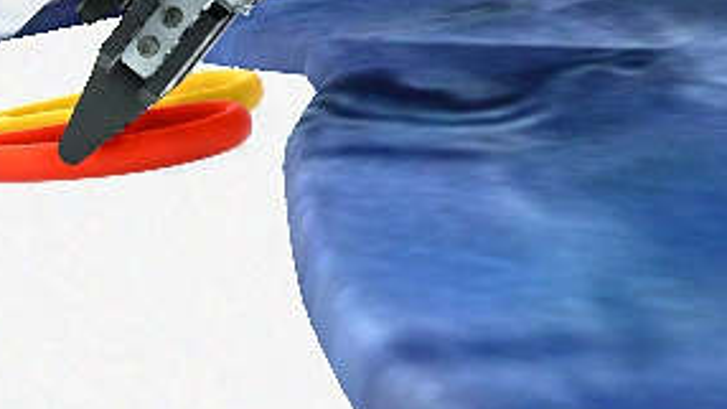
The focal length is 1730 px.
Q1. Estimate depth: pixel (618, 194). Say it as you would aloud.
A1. Three hundred seven millimetres

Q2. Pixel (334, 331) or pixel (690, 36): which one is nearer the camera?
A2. Pixel (334, 331)

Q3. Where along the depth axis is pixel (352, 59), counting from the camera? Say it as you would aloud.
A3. Five hundred fifteen millimetres

